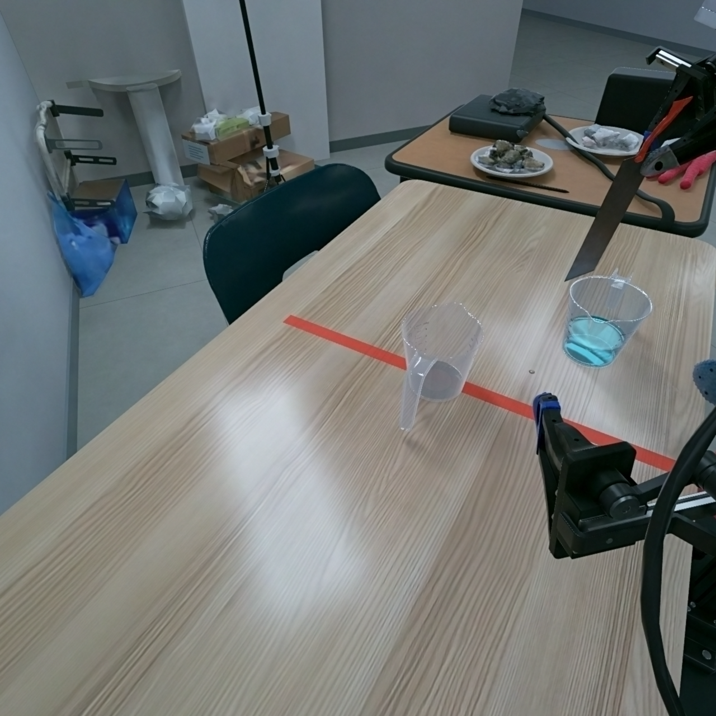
(1) Calculate the distance from the blue liquid container seen at (596, 331) to the surface at (391, 499).
A) 15 centimetres
B) 65 centimetres
C) 31 centimetres
Solution: C
(2) Could you check if the blue liquid container seen at (596, 331) is closer to the camera than 40 centimetres?
A) Yes
B) No
Solution: B
(3) Can you tell me whether the surface at (391, 499) or the surface at (711, 182) is closer to the camera?
A) the surface at (391, 499)
B) the surface at (711, 182)
Solution: A
(4) What's farther from the viewpoint: the surface at (511, 149) or the surface at (313, 688)?
A) the surface at (511, 149)
B) the surface at (313, 688)
Solution: A
(5) What is the depth value of the surface at (276, 611)?
A) 61 centimetres
B) 42 centimetres
Solution: B
